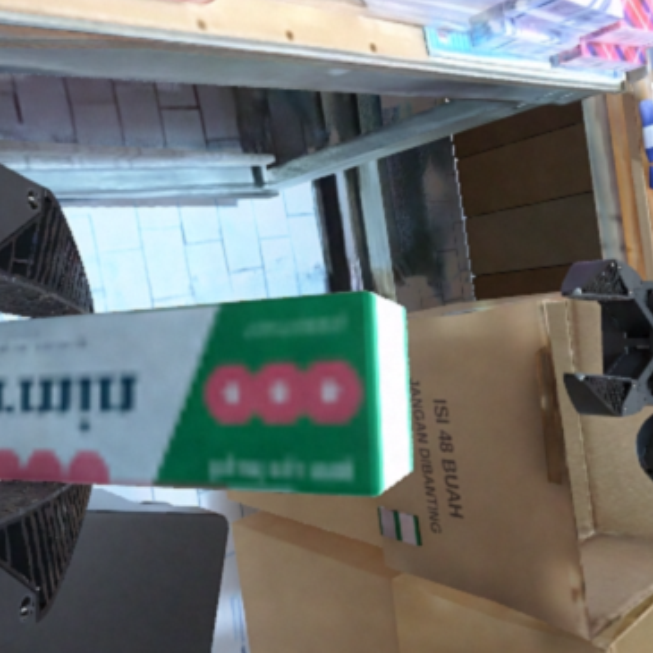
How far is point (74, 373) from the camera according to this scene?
0.524 ft

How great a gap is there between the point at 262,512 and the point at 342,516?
37.2cm

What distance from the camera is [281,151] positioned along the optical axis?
152.7 cm

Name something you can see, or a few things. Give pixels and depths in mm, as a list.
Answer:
- toothpaste box (106, 419): 155 mm

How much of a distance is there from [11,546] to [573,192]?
1.816 m

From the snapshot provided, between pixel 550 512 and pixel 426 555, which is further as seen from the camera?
pixel 426 555

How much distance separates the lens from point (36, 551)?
14.0 centimetres

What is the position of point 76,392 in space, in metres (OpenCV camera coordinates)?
(-0.064, 0.017, 0.159)

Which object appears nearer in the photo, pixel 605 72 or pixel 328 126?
pixel 605 72

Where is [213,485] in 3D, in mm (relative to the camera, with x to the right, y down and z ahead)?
(-26, 36, 144)

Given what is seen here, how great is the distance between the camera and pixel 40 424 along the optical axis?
162 millimetres

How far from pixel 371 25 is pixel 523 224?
4.621ft

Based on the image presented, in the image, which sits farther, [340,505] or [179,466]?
[340,505]

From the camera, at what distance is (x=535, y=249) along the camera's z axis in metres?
1.851

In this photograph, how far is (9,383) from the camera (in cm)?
16.7

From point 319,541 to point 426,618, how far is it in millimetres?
304

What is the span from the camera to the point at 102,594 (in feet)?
2.979

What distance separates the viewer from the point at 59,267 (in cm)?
15.7
